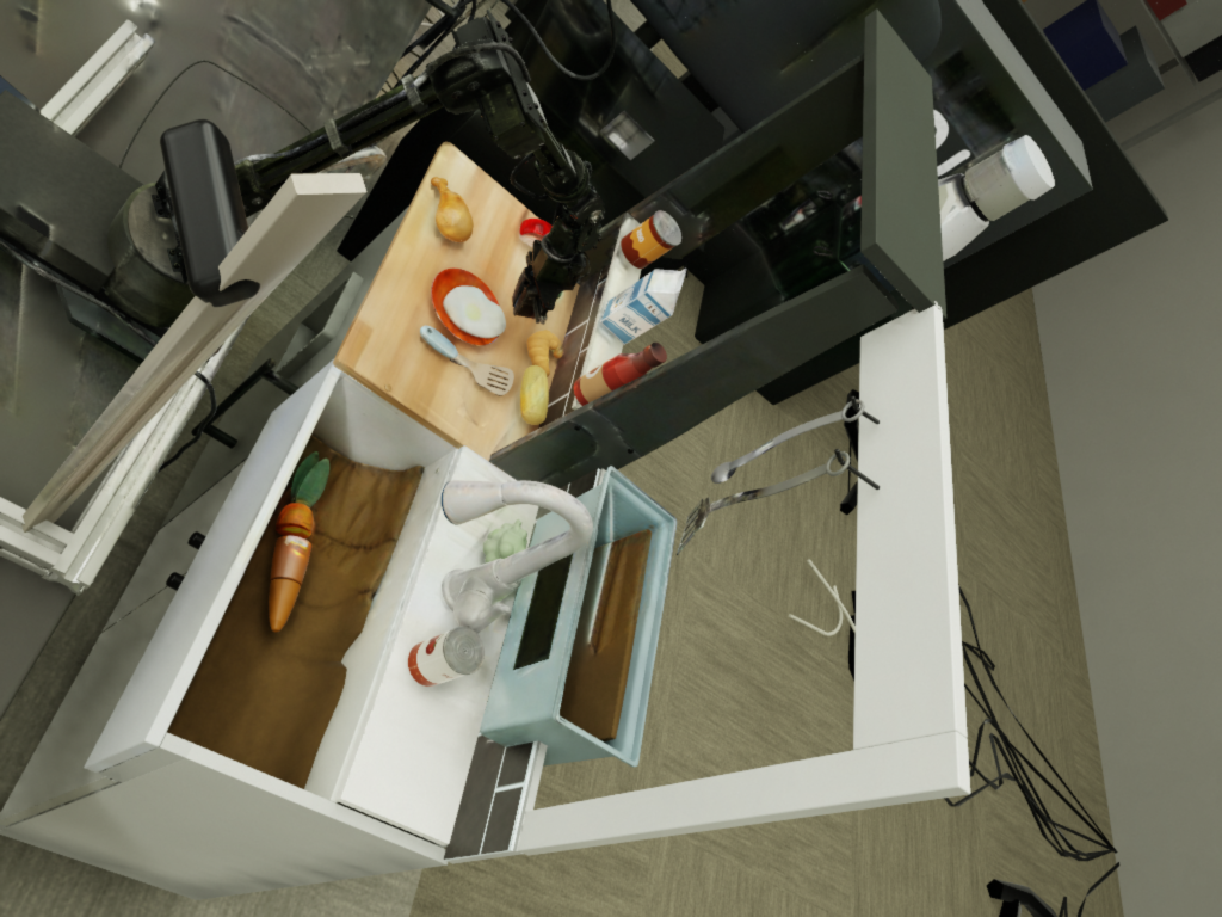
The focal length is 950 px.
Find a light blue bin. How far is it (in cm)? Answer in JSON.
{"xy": [572, 676], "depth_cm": 89.1}
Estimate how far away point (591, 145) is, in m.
1.45
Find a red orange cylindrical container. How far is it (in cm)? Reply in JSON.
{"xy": [664, 237], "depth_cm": 106.8}
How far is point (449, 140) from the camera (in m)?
1.49
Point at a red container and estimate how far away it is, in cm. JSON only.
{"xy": [618, 368], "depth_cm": 90.6}
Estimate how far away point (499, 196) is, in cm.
119.7
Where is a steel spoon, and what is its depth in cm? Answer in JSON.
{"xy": [723, 474], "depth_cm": 78.8}
